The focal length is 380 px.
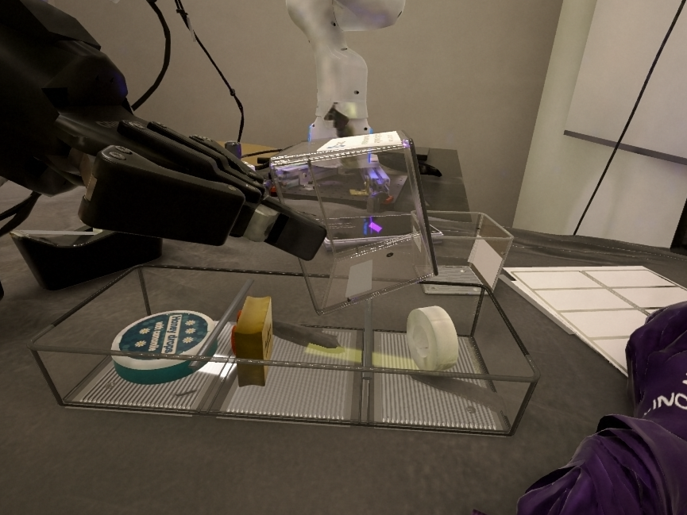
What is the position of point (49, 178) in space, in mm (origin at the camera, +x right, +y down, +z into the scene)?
(-136, -37, 179)

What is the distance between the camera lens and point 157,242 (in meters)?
0.504

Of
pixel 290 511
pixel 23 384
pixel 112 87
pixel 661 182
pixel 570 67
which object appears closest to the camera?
pixel 112 87

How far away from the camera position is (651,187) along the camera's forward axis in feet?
2.833

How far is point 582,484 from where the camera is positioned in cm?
17.6

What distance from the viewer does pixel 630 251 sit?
0.580m

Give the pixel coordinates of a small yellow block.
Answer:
(259, 343)

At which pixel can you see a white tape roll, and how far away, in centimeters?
(427, 350), 31.9 centimeters

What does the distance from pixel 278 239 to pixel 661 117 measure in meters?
1.070

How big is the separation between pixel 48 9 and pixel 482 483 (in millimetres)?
334

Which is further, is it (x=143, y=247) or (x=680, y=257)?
(x=680, y=257)

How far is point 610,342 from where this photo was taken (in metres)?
0.358

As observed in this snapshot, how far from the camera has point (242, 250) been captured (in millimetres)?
548

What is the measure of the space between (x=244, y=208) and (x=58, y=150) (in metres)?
0.076

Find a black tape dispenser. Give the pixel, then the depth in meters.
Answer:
(79, 247), 0.429 meters

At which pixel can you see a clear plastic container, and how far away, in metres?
(343, 177), 0.200 metres

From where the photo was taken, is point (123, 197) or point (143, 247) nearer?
point (123, 197)

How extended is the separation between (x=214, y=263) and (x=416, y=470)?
1.193 feet

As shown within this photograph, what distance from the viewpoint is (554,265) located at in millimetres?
537

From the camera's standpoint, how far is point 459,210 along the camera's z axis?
0.780m

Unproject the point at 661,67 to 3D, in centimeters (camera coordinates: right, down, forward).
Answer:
(77.6, -46.6, 88.1)
